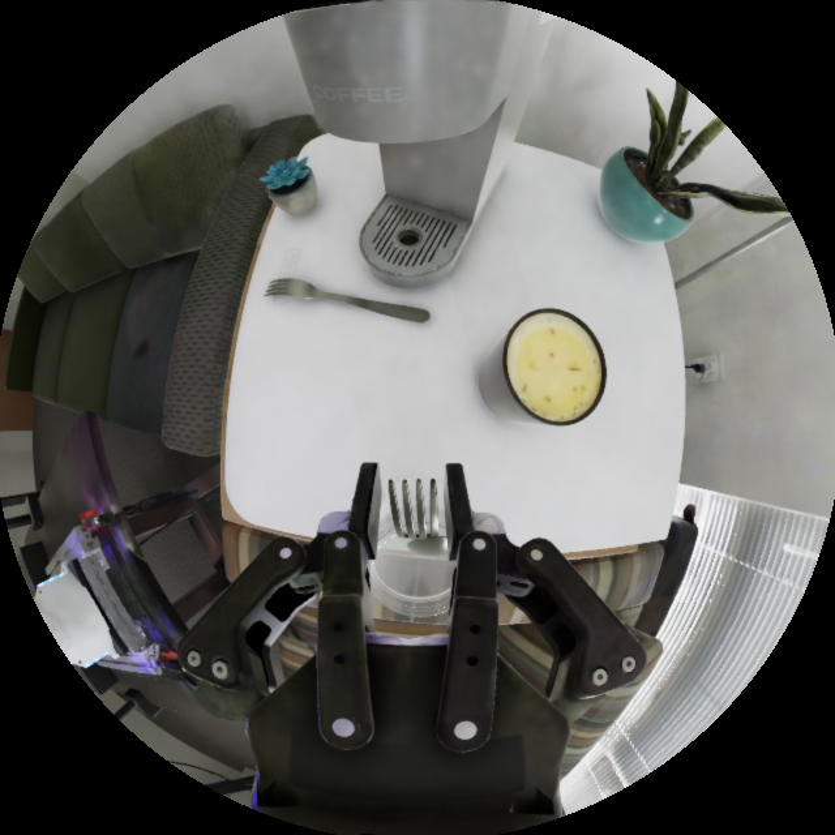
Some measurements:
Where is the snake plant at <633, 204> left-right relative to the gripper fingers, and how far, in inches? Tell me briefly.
About 10.4 inches right, I think.
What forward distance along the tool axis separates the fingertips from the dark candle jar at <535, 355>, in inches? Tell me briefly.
3.9 inches along the approach axis.
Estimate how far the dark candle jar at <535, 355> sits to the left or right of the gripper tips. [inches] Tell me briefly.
3.5 inches right or so.
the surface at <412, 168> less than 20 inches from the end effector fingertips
yes
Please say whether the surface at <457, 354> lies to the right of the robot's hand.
yes
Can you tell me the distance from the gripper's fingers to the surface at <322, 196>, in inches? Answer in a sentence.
The surface at <322, 196> is 15.1 inches away.
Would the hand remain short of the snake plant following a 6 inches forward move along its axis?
yes
